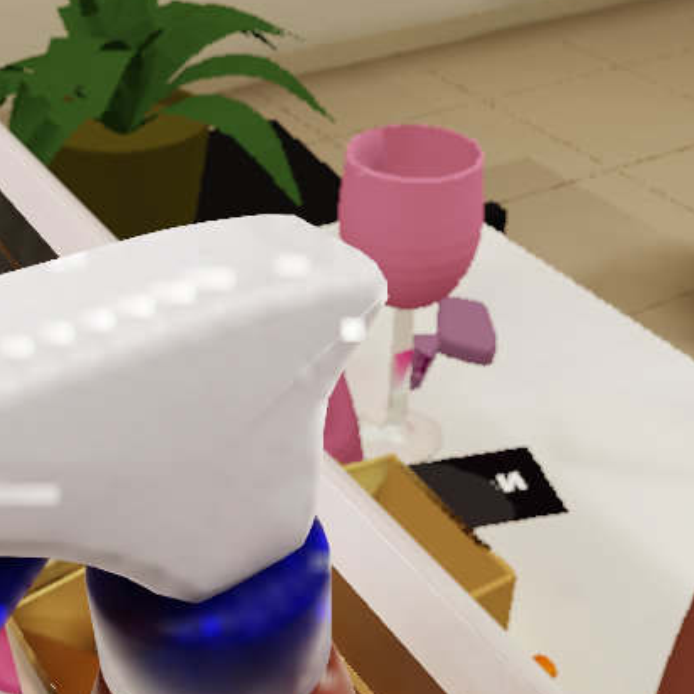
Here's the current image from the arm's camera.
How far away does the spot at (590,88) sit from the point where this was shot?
176 mm
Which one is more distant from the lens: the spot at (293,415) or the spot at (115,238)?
the spot at (115,238)
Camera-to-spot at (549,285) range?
198 mm
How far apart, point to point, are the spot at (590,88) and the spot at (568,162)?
13 mm
